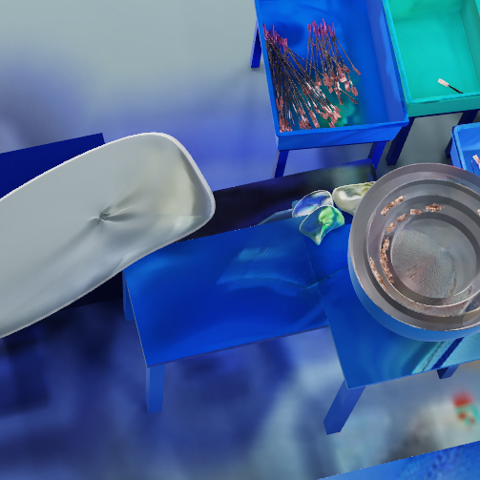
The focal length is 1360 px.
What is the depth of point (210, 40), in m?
4.917
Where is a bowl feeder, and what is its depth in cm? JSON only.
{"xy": [437, 298], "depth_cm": 363.6}
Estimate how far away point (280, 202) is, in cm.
435.3
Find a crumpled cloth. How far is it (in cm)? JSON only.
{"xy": [319, 226], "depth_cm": 401.4}
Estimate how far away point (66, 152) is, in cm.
417.8
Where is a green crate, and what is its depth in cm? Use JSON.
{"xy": [427, 26], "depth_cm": 450.8}
